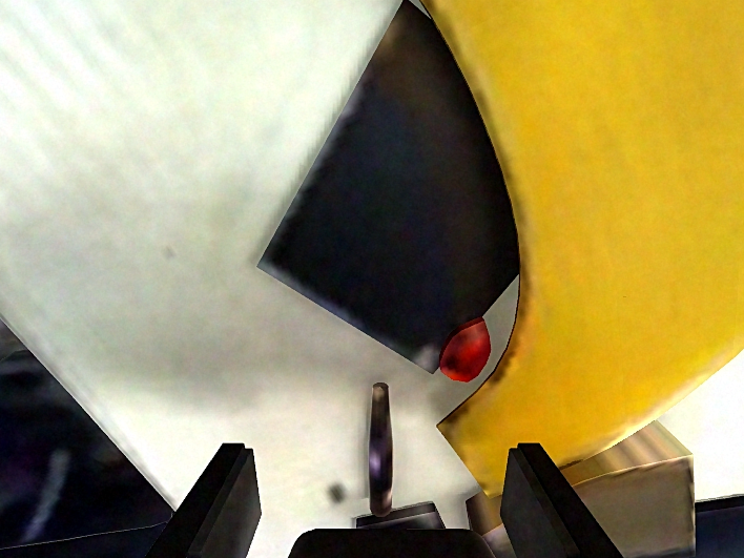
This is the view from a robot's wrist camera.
Getting the TCP in line with the spot at pixel (348, 259) takes 1 cm to the left and 7 cm up.
Getting the TCP in line with the spot at pixel (437, 181) takes 2 cm to the right and 9 cm up.
The slim tapered rod lies ahead of the gripper tips, along the gripper axis, by 4 cm.
Ignoring sideways offset, the spot at pixel (348, 259) is ahead of the fingertips along the approach axis by 3 cm.
Only counting the approach direction, the spot at pixel (437, 181) is forward of the fingertip plane by 3 cm.
